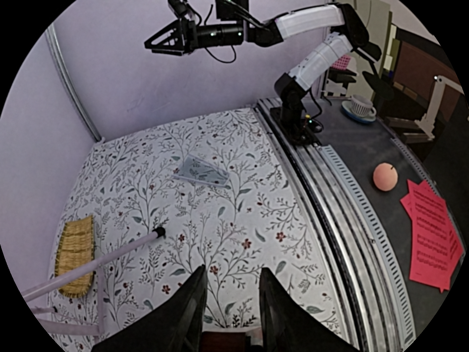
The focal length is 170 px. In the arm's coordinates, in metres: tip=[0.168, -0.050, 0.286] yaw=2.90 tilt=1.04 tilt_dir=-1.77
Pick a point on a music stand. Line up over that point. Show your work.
Music stand: at (94, 264)
Going straight down, the gripper lands at: (243, 286)
Error right in the picture ≈ -0.190 m
Error up in the picture ≈ -0.015 m, after correcting for the viewing angle (in raw pixels, the point is above the landing spot)
Picture right, in the arm's axes = (cos(yaw), sin(yaw)) = (cos(2.90), sin(2.90)) = (-0.971, 0.239)
Picture up, in the arm's axes = (-sin(yaw), cos(yaw)) = (-0.239, -0.971)
Move = error right × picture right + error up × picture up = -0.190 × (-0.971, 0.239) + (-0.015) × (-0.239, -0.971) = (0.188, -0.031) m
Target = tip + move = (0.168, -0.050) + (0.188, -0.031) = (0.356, -0.081) m
Length of the move = √(0.188² + (-0.031)²) = 0.191 m
Lined up before the move (within 0.02 m)? 0.191 ≥ 0.02, so no
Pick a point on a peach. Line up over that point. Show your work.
Peach: at (388, 176)
Going straight down, the gripper lands at: (243, 286)
Error right in the picture ≈ 0.341 m
Error up in the picture ≈ 0.173 m
Picture right, in the arm's axes = (cos(yaw), sin(yaw)) = (cos(2.90), sin(2.90)) = (-0.971, 0.239)
Picture up, in the arm's axes = (-sin(yaw), cos(yaw)) = (-0.239, -0.971)
Move = error right × picture right + error up × picture up = 0.341 × (-0.971, 0.239) + 0.173 × (-0.239, -0.971) = (-0.372, -0.086) m
Target = tip + move = (0.168, -0.050) + (-0.372, -0.086) = (-0.204, -0.136) m
Length of the move = √((-0.372)² + (-0.086)²) = 0.382 m
Lined up before the move (within 0.02 m)? 0.382 ≥ 0.02, so no
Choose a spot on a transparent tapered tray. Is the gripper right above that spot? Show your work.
Transparent tapered tray: at (192, 173)
Going straight down, the gripper lands at: (243, 286)
Error right in the picture ≈ -0.120 m
Error up in the picture ≈ 0.239 m
Picture right, in the arm's axes = (cos(yaw), sin(yaw)) = (cos(2.90), sin(2.90)) = (-0.971, 0.239)
Picture up, in the arm's axes = (-sin(yaw), cos(yaw)) = (-0.239, -0.971)
Move = error right × picture right + error up × picture up = -0.120 × (-0.971, 0.239) + 0.239 × (-0.239, -0.971) = (0.059, -0.261) m
Target = tip + move = (0.168, -0.050) + (0.059, -0.261) = (0.227, -0.311) m
Length of the move = √(0.059² + (-0.261)²) = 0.268 m
Lined up (within 0.02 m)? 0.268 ≥ 0.02, so no
